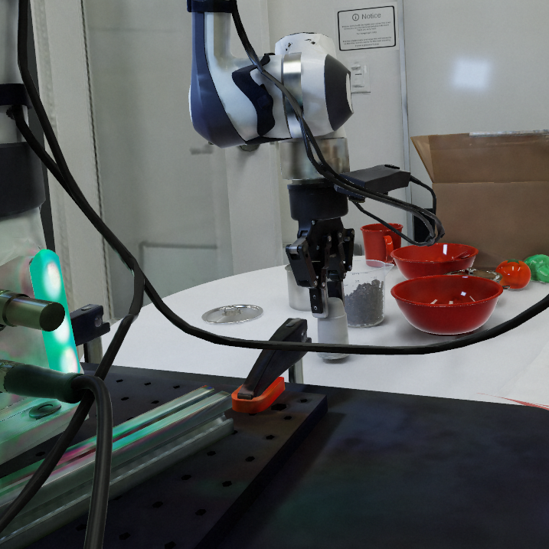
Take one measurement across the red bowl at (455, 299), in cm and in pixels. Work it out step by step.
Physical size ≈ 13.4 cm
Opposite edges: (398, 305), (495, 305)
Size in pixels = 495 − 398 = 97 px
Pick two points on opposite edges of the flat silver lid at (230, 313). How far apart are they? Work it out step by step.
Physical size ≈ 9.9 cm
Opposite edges: (201, 317), (263, 310)
Size in pixels = √((263 − 201)² + (317 − 310)²) = 62 px
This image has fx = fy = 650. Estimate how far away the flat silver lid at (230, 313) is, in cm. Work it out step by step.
Depth = focal length × physical size ÷ size in pixels = 650 × 9.9 ÷ 62 = 103.8 cm
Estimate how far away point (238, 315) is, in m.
1.048
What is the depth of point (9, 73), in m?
0.334
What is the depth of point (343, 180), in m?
0.656
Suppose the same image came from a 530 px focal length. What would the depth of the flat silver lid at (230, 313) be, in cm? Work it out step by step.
Depth = focal length × physical size ÷ size in pixels = 530 × 9.9 ÷ 62 = 84.6 cm
